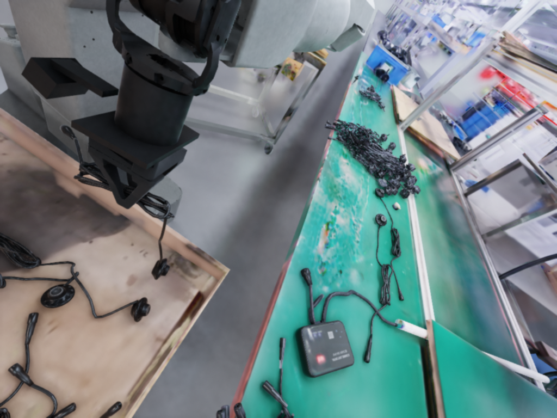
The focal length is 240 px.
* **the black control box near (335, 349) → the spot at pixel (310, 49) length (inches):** 19.3
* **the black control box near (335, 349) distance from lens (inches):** 16.3
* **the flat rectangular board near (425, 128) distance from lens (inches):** 66.6
